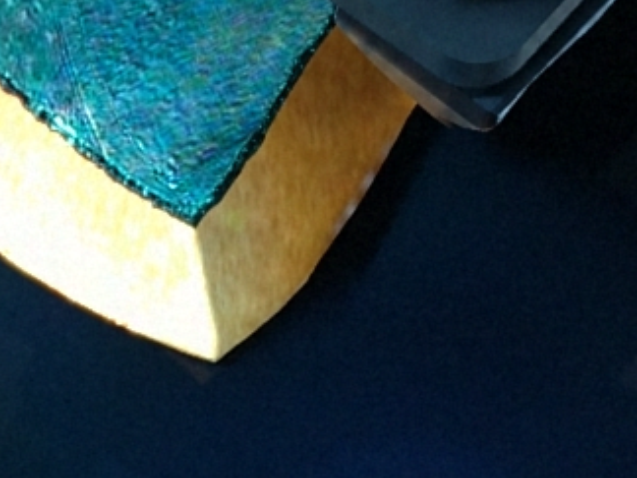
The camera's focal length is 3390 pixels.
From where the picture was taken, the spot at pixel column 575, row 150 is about 428 millimetres away.
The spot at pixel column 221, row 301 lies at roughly 408 millimetres from the camera.
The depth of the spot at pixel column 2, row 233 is 422 millimetres.
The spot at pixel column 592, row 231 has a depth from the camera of 423 millimetres.
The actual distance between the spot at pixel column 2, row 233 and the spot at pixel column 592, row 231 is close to 73 millimetres.
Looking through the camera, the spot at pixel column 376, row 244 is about 422 millimetres away.
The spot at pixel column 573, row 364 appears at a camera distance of 416 millimetres.
